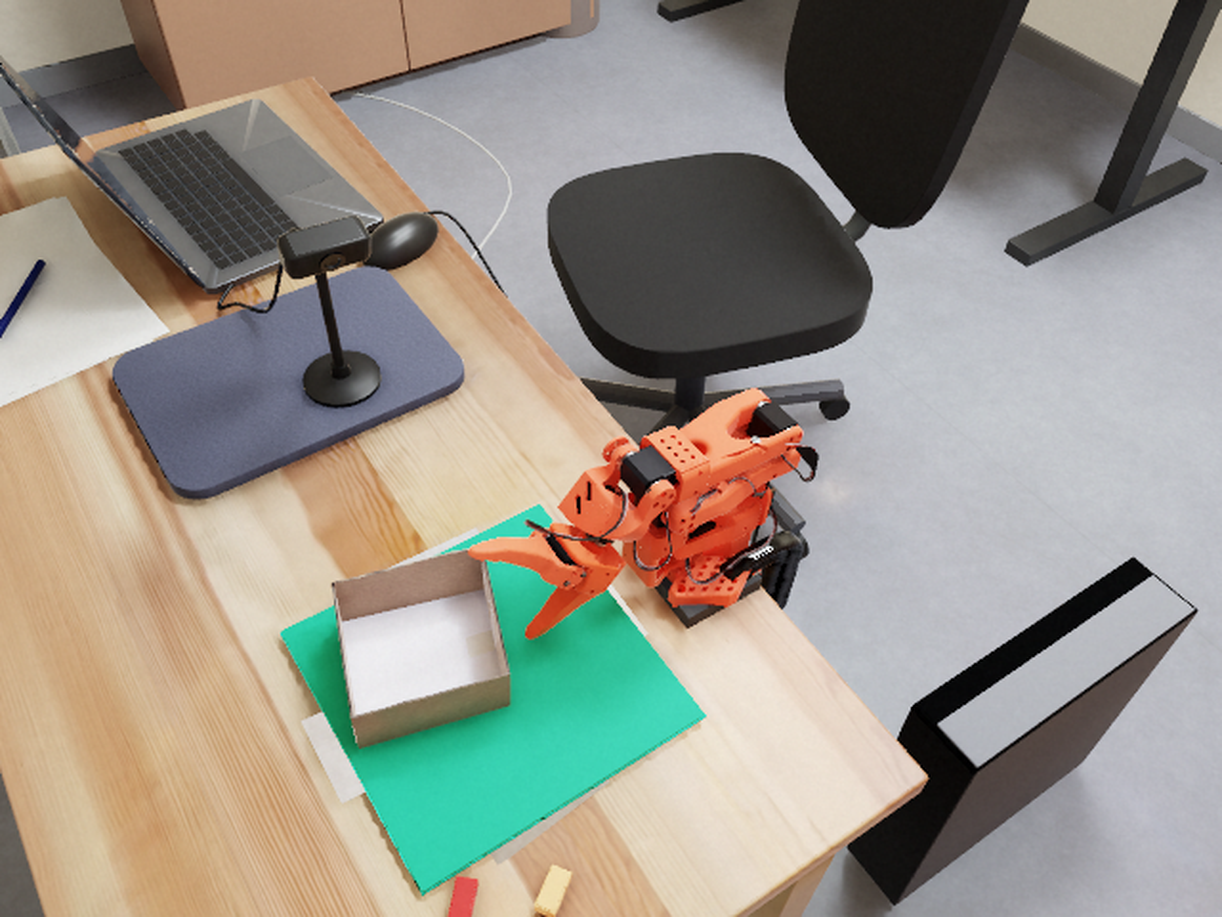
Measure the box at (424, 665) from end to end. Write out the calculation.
Real size ≈ 13.0 cm
Opposite edges: (399, 565), (439, 725)
Size in pixels = √((439 − 399)² + (725 − 565)²) = 165 px
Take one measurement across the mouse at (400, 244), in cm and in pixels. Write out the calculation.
Real size ≈ 5.5 cm
Opposite edges: (388, 219), (409, 263)
Size in pixels = √((409 − 388)² + (263 − 219)²) = 49 px
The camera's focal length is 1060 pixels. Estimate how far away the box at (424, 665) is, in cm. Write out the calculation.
Distance from the camera = focal length × real size ÷ size in pixels = 1060 × 13.0 ÷ 165 = 83.5 cm
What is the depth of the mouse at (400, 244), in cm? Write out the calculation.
Distance from the camera = focal length × real size ÷ size in pixels = 1060 × 5.5 ÷ 49 = 119.0 cm
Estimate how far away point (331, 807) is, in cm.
78.5
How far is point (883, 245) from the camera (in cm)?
246.4
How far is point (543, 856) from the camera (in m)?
0.767
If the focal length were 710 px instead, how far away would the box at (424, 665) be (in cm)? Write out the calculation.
Distance from the camera = focal length × real size ÷ size in pixels = 710 × 13.0 ÷ 165 = 55.9 cm
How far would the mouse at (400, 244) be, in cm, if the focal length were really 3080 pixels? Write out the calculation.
Distance from the camera = focal length × real size ÷ size in pixels = 3080 × 5.5 ÷ 49 = 345.7 cm
